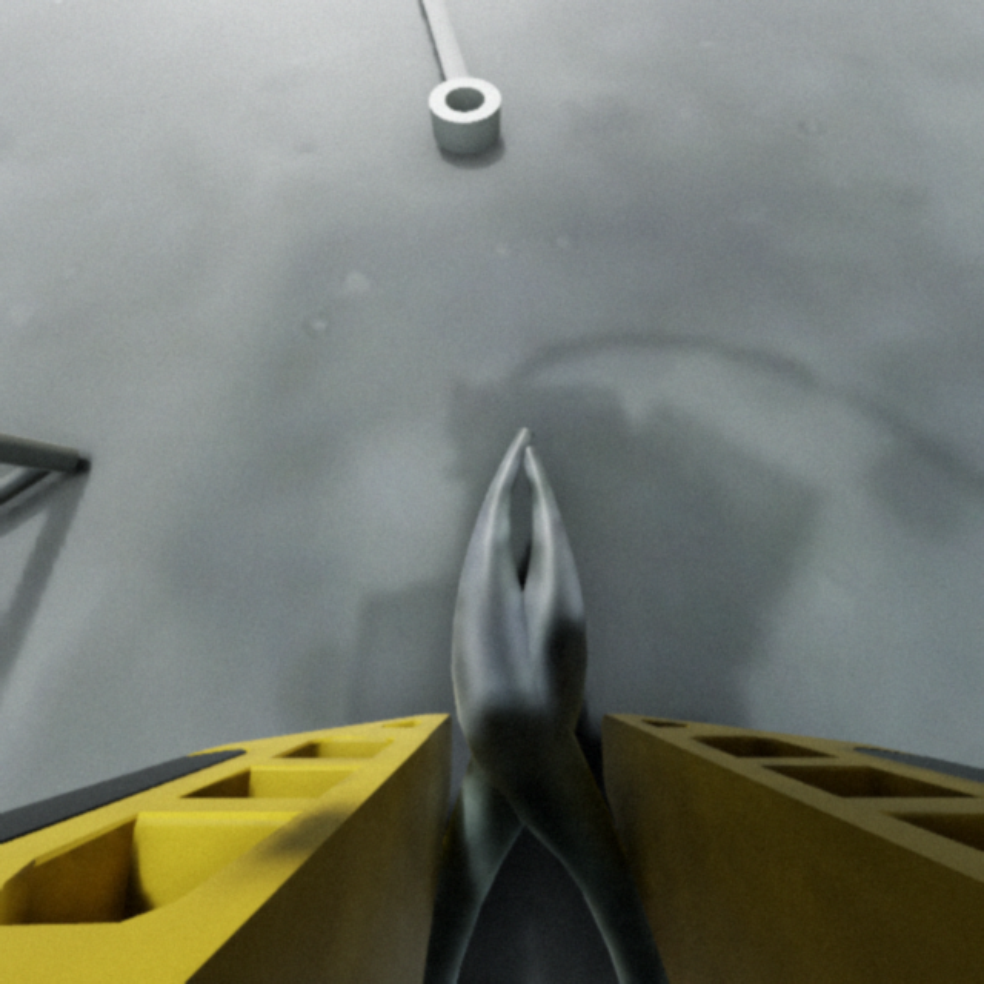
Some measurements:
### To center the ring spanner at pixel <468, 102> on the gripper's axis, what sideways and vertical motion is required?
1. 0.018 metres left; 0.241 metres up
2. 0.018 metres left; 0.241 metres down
1

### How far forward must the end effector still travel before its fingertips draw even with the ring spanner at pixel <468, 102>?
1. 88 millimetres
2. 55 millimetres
2

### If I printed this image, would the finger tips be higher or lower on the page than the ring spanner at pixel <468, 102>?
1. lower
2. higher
1

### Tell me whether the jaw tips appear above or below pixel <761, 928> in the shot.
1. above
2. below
1

